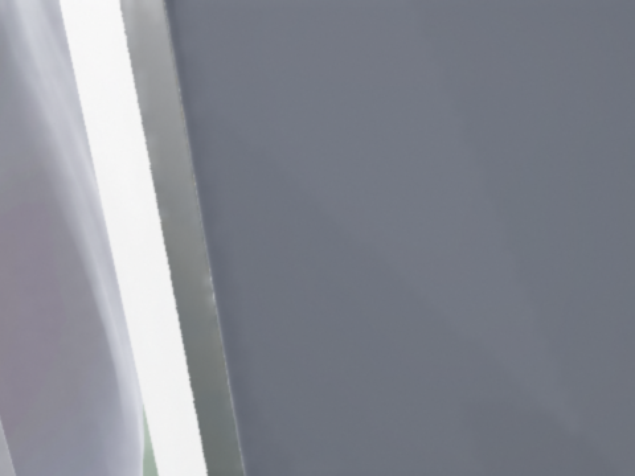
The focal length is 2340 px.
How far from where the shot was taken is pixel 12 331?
1061 mm

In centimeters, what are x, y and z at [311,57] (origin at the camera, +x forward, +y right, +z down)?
(74.0, -0.2, -5.7)

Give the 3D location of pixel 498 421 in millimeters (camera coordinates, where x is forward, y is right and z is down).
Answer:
(876, 68, 69)

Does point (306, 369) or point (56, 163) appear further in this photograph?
point (56, 163)

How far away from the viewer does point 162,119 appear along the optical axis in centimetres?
74.7

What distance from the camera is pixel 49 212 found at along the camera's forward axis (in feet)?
3.46

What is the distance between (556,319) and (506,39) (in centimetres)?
13.5

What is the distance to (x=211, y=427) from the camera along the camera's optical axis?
0.85 m

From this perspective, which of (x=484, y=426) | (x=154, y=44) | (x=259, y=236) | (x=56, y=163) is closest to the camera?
(x=154, y=44)

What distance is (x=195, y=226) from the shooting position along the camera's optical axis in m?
0.78

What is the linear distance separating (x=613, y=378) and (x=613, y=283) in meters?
0.05

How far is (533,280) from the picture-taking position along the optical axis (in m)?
0.83

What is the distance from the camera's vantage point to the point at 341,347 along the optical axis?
833 mm

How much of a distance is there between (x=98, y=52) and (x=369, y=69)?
0.288 feet

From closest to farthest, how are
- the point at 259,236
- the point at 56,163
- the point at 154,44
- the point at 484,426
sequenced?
the point at 154,44
the point at 259,236
the point at 484,426
the point at 56,163

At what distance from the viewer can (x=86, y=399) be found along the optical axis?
3.669 feet

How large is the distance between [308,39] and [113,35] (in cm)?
6.2

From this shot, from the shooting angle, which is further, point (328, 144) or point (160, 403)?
point (160, 403)

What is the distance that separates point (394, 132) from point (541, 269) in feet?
0.30

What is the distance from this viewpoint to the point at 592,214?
2.662 ft

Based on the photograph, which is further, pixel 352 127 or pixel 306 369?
pixel 306 369

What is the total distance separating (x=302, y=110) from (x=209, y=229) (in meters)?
0.06

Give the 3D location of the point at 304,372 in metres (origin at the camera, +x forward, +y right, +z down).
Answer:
(0.839, -0.005, 0.048)
